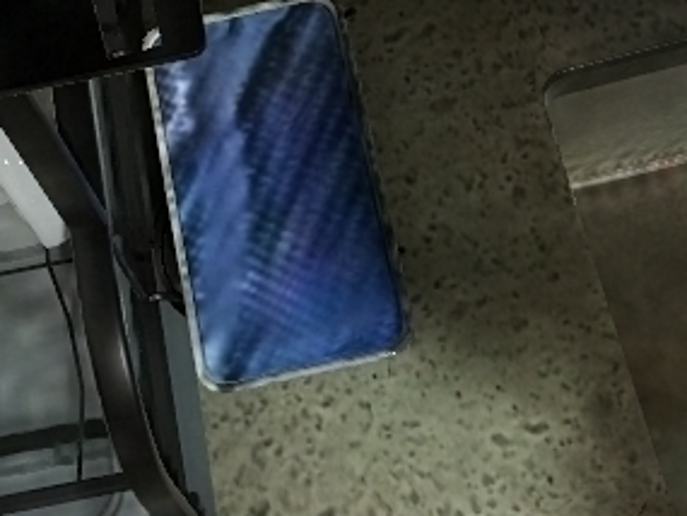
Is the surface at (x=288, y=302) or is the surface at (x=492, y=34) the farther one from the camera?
The surface at (x=492, y=34).
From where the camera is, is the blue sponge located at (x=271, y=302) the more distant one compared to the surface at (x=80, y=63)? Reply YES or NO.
YES.
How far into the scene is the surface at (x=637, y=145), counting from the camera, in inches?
33.8 in.
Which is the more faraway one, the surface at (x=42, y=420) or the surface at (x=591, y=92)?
The surface at (x=591, y=92).
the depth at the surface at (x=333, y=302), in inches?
24.3 in.
